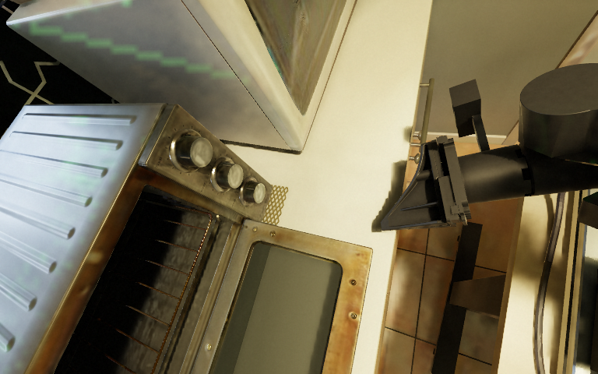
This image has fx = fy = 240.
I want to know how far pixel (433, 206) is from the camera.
~0.289 m
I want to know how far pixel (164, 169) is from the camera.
~0.231 m
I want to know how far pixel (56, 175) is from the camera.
~0.251 m
